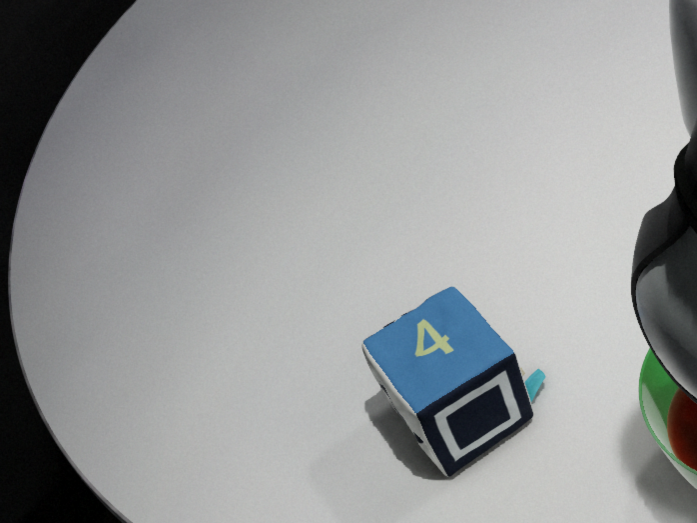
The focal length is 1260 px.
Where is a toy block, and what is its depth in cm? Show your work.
Pixel: (454, 410)
Opposite edges: (412, 310), (502, 439)
Size in the image = sqrt((502 - 412)**2 + (439 - 310)**2) = 157 px
True size ~ 10.9 cm
Distance = focal length * true size / size in the image = 1260 * 10.9 / 157 = 87.5 cm
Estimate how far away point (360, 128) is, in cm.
111.3
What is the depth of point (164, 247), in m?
1.067
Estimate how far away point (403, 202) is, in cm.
104.4
